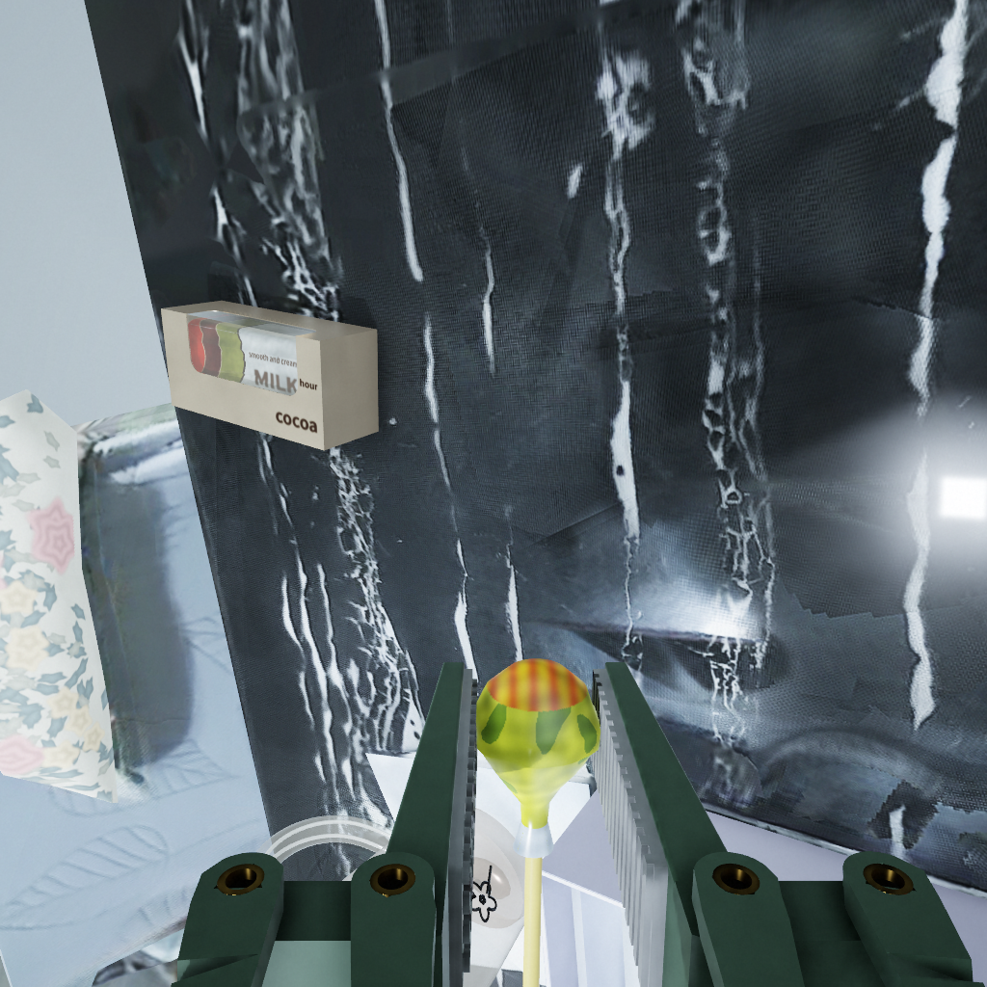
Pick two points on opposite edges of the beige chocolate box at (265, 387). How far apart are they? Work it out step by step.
Physical span ~ 5.7 cm
Opposite edges: (258, 430), (280, 311)
Apparent span = sqrt((280 - 258)**2 + (430 - 311)**2) = 121 px
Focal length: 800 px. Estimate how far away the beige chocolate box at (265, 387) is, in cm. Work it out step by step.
Distance = focal length * physical span / apparent span = 800 * 5.7 / 121 = 37.7 cm
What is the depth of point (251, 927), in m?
0.10
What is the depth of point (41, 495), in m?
0.50
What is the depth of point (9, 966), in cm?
60.7
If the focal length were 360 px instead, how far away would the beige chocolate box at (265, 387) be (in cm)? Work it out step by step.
Distance = focal length * physical span / apparent span = 360 * 5.7 / 121 = 17.0 cm
